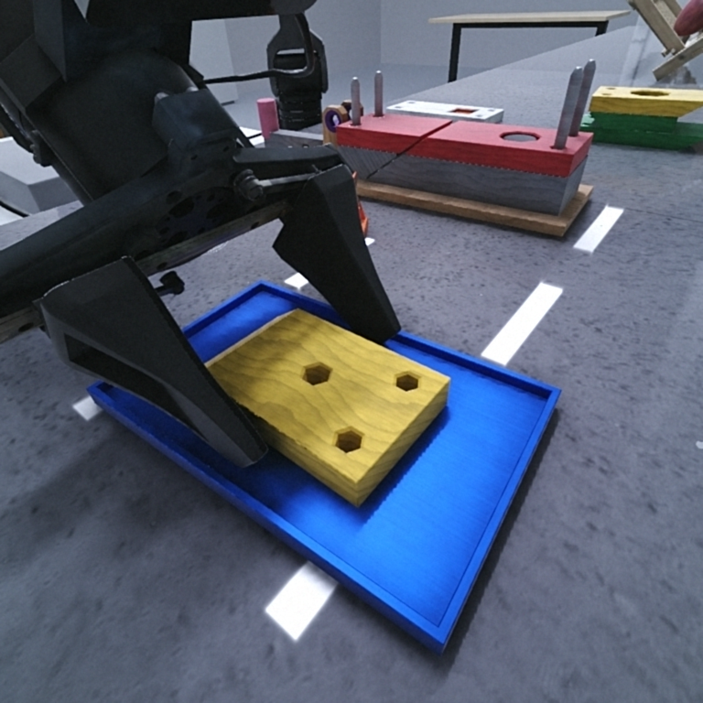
**Work out which of the tray at (486, 438) and the red slab at (459, 144) is closer to the camera.**
tray

**camera distance: the yellow slab at (614, 101) less than the point at (373, 693)? Answer yes or no.**
no

**What's the z-distance of the point at (82, 88) from the camera? I need it in metres. Just the number.**
0.132

**Would you say the point at (173, 181) sits under 0.08 m away from the camera? Answer yes or no.**
no

**Please give distance of the yellow slab at (614, 101) from the point at (82, 88). I need it in metres. Just the number.**
0.471

**Calculate the distance from the tray at (486, 438) to the point at (20, 665). I need it in metres. Just the number.**
0.149

**As seen in the photo, which lies farther from the camera: the point at (632, 126) or the point at (494, 565)?**
point at (632, 126)

